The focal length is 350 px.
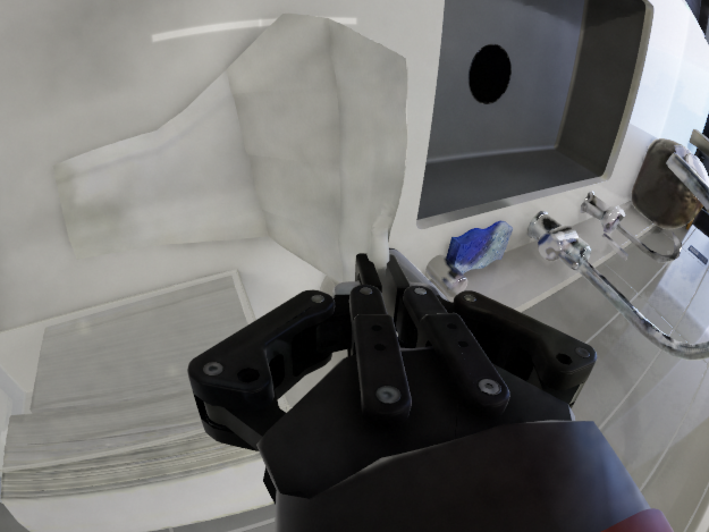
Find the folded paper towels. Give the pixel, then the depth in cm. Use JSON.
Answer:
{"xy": [216, 501], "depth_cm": 18.4}

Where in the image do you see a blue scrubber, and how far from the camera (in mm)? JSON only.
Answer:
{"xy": [475, 256], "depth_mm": 479}

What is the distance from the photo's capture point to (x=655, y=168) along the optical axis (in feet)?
2.122

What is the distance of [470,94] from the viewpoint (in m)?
0.527

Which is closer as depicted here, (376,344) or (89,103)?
(376,344)

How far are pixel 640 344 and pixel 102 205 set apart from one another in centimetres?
71.3

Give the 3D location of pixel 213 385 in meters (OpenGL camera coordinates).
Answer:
(-0.035, -0.030, -0.079)

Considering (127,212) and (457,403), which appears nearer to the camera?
(457,403)

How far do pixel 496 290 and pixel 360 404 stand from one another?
1.480ft

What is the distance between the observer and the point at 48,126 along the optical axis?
164mm

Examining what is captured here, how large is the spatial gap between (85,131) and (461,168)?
1.784ft

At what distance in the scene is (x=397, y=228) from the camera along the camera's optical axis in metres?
0.395

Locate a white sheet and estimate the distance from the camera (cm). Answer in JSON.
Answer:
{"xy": [276, 133], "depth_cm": 22.9}

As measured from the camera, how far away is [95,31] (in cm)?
14.6

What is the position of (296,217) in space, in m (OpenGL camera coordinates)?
(-0.044, 0.037, -0.265)

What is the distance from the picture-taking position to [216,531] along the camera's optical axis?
23.9 centimetres

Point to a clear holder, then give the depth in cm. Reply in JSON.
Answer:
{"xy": [14, 383], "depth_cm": 18.4}

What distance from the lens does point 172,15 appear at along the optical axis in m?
0.167

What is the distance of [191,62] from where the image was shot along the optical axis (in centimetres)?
19.5

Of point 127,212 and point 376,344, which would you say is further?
point 127,212

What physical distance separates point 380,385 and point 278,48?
0.662 feet
